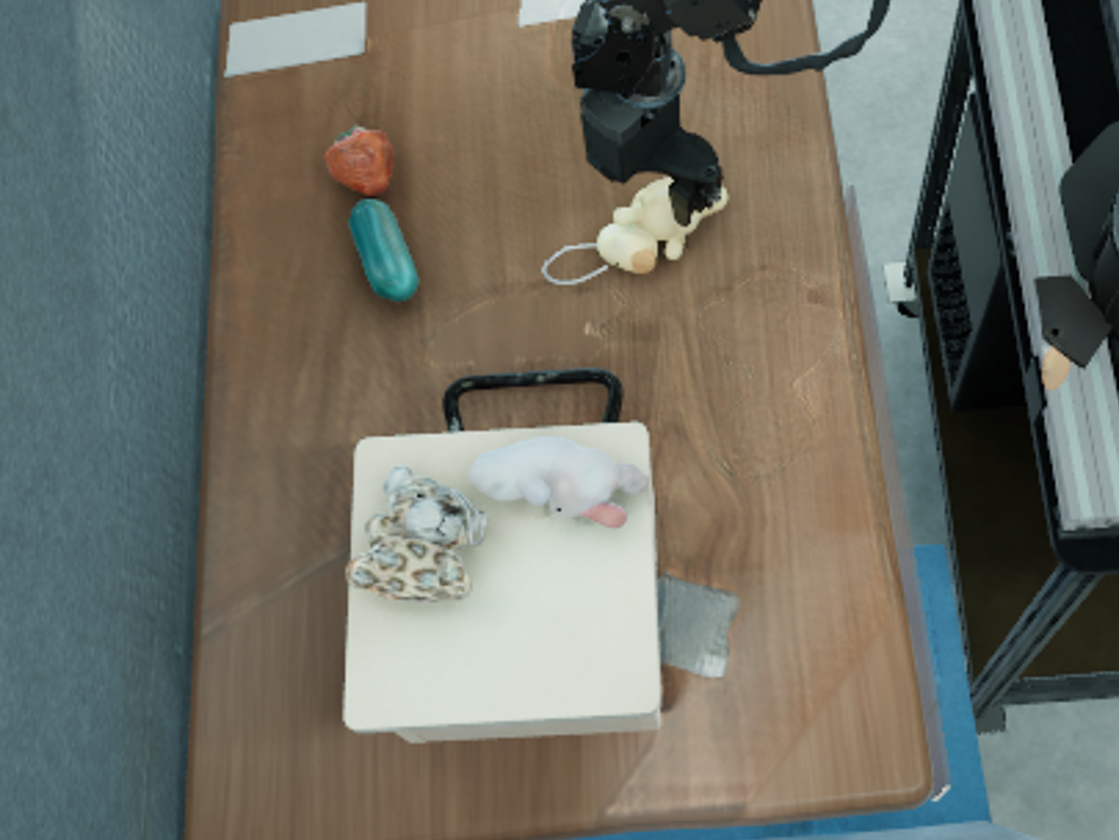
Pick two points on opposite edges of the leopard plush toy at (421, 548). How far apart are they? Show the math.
True span ≈ 6.0 cm
Opposite edges: (398, 601), (449, 486)
Span in the image = √((449 - 398)² + (601 - 486)²) = 126 px
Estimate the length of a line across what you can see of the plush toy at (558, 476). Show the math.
True span ≈ 3.6 cm
Opposite edges: (550, 510), (569, 439)
Span in the image = √((569 - 550)² + (510 - 439)²) = 73 px
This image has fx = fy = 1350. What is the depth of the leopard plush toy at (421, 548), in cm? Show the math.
Distance from the camera = focal length · true span / span in the image = 1350 · 6.0 / 126 = 64.3 cm
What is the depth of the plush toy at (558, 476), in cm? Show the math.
Distance from the camera = focal length · true span / span in the image = 1350 · 3.6 / 73 = 66.6 cm
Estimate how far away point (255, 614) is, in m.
0.756
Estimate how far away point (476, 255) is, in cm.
83.7
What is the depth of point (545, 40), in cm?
89.6
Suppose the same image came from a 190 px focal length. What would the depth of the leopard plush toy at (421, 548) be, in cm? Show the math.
Distance from the camera = focal length · true span / span in the image = 190 · 6.0 / 126 = 9.0 cm
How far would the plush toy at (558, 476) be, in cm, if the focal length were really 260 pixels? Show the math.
Distance from the camera = focal length · true span / span in the image = 260 · 3.6 / 73 = 12.8 cm
